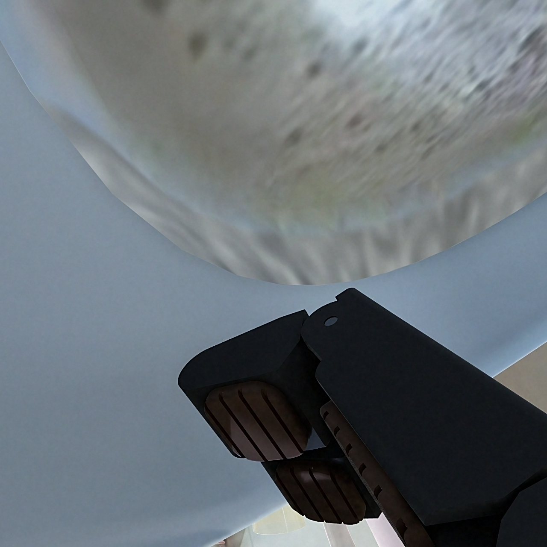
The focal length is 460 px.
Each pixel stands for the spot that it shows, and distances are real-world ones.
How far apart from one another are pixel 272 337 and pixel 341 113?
0.092m

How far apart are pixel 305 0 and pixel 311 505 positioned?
11.2 cm

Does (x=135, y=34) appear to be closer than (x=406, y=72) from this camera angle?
Yes

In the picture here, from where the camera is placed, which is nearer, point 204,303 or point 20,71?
point 20,71

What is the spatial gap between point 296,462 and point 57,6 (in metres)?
0.094

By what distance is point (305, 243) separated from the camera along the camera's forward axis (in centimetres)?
17.2

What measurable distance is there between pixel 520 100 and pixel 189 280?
17.8 centimetres

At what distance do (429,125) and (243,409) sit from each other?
14.6 centimetres

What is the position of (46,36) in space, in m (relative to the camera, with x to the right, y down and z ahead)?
(-0.036, -0.037, 0.073)

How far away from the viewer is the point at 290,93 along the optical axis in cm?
12.9

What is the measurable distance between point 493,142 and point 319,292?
12.5cm

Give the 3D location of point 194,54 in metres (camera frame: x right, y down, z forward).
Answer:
(-0.018, -0.049, 0.105)

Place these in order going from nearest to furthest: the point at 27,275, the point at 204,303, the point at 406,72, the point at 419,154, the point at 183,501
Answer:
the point at 27,275
the point at 183,501
the point at 204,303
the point at 406,72
the point at 419,154

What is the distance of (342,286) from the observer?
18.3 centimetres

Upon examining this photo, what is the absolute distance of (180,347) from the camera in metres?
0.098

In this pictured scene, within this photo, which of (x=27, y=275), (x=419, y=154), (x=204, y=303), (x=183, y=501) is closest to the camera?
(x=27, y=275)

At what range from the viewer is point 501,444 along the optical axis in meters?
0.046

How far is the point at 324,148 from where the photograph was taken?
157mm

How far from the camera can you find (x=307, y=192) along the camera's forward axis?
0.172 meters

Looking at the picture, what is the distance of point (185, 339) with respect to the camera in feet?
0.333

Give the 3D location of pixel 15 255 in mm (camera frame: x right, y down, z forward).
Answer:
(-31, -2, 55)

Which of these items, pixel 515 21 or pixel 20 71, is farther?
pixel 515 21

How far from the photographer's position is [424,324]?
20.2cm
